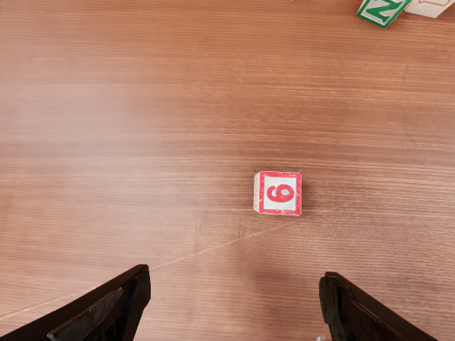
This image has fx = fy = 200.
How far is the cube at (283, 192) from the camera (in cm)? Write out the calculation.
True span ≈ 3.6 cm
Edge pixels: (253, 192), (301, 193)
Span in the image = sqrt((301 - 253)^2 + (193 - 192)^2) = 48 px
Distance = focal length * true span / span in the image = 200 * 3.6 / 48 = 15.0 cm
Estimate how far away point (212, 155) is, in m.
0.18
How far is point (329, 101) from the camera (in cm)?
18.1
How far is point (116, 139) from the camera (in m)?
0.18
